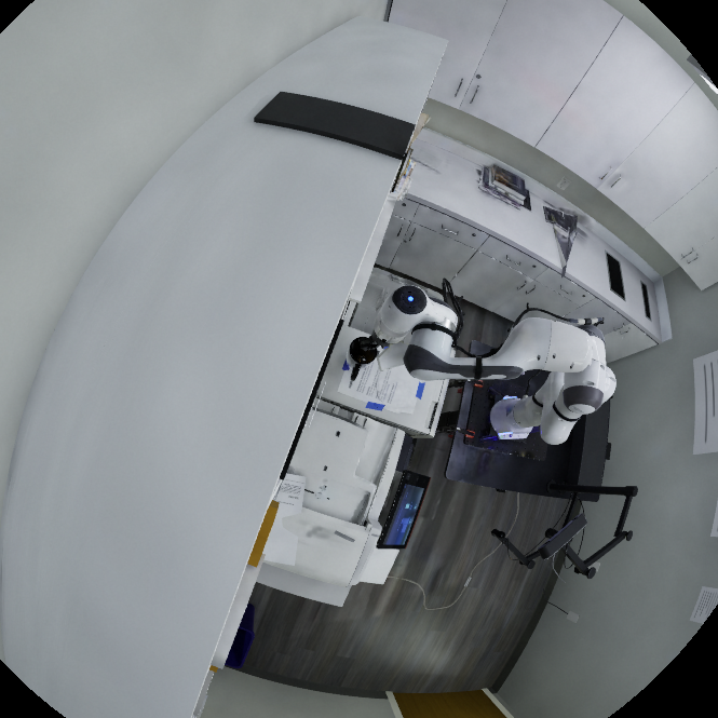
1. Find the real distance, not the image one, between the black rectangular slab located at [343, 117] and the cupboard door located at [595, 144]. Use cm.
about 155.7 centimeters
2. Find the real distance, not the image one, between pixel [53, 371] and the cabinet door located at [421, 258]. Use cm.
about 210.8 centimeters
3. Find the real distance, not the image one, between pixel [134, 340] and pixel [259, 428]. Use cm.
about 15.7 centimeters
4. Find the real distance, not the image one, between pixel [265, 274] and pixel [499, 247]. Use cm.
about 178.4 centimeters
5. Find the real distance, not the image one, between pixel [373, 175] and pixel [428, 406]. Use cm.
about 89.9 centimeters
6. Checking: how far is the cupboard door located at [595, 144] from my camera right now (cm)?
about 101.7 centimeters
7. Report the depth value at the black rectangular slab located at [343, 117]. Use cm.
about 37.3 centimeters
